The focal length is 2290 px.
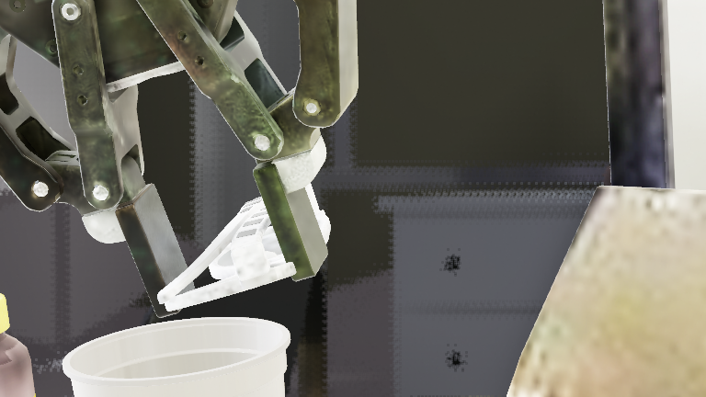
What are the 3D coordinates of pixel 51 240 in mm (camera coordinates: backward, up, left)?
(-1815, -33, 239)

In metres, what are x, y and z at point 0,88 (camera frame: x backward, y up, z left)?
(-0.706, 0.034, 0.109)

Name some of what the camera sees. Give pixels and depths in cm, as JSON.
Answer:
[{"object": "white sunglasses", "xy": [238, 265], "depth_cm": 66.8}]

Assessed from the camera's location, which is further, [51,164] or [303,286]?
[303,286]

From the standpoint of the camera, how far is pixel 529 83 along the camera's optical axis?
1.592 metres

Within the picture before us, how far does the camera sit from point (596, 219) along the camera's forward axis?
152.0cm

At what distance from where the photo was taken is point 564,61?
1.577 m

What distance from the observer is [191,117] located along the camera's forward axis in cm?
173.6

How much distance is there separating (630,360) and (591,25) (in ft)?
0.771

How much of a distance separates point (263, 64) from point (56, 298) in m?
1.156

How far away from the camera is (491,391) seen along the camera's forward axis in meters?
1.635

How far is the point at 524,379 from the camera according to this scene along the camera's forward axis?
155.0 centimetres

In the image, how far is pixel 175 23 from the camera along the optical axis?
0.662 metres

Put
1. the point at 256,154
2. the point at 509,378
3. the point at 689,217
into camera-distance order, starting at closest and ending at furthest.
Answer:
1. the point at 256,154
2. the point at 689,217
3. the point at 509,378

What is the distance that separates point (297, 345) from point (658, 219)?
344 millimetres

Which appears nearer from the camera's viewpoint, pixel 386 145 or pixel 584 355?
pixel 584 355

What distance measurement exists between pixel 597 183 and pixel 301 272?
0.908 m

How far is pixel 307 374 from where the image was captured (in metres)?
1.710
